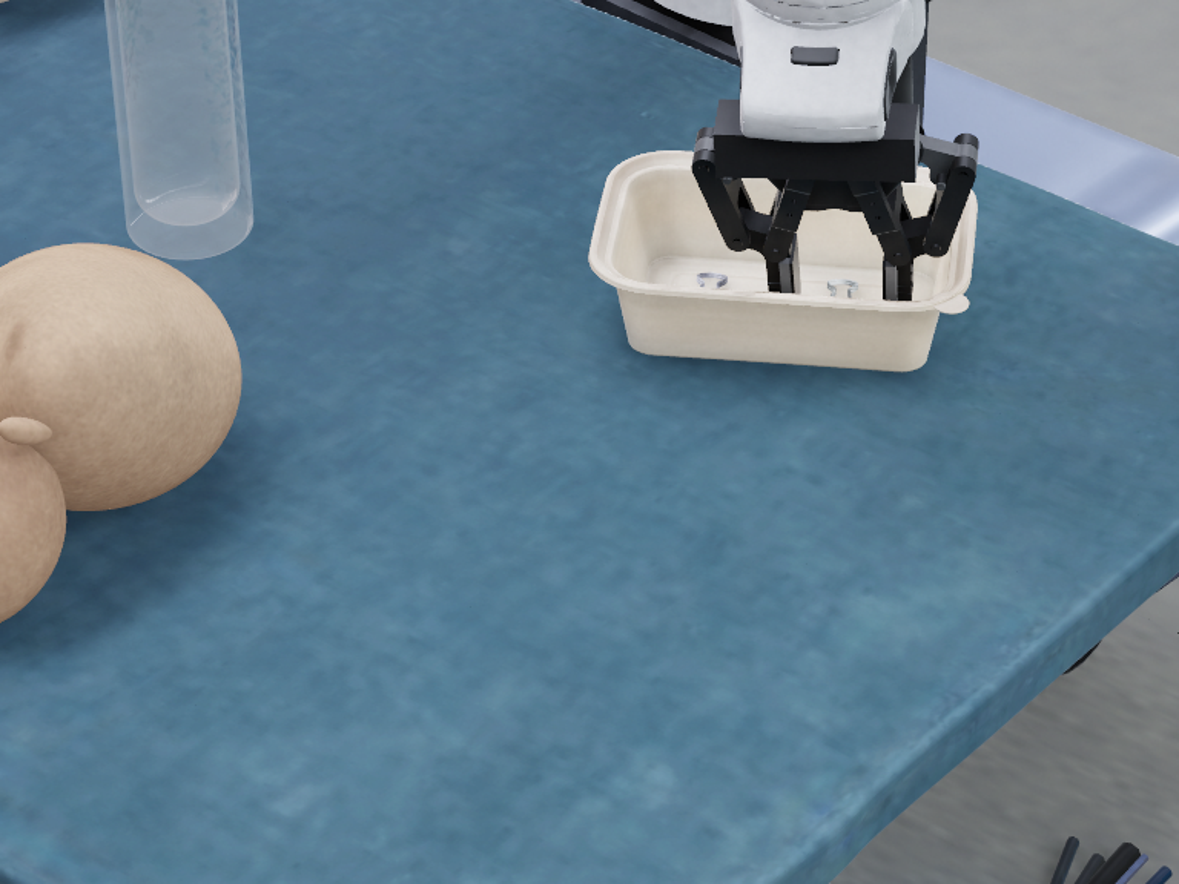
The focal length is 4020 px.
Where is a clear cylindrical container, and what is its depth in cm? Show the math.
Location: (163, 83)
Edges: (116, 132), (246, 122)
Apparent size = √((246 − 116)² + (132 − 122)²) = 130 px
Physical size ≈ 6.5 cm
Distance from the camera = focal length × physical size / apparent size = 4020 × 6.5 / 130 = 201.0 cm
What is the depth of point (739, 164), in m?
1.804
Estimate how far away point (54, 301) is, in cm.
178.1
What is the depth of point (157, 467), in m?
1.827
